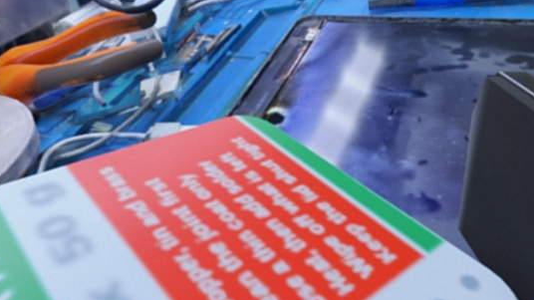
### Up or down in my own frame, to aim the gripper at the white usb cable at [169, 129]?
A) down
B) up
A

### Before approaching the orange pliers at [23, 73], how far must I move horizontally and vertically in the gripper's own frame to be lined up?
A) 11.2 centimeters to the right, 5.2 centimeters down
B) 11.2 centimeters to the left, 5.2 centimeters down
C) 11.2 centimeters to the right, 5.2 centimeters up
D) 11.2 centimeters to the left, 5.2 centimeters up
B

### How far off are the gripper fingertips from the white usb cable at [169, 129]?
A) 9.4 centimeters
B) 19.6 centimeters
B

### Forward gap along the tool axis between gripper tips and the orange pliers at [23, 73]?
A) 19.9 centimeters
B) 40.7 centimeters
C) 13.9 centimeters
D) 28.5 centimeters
A

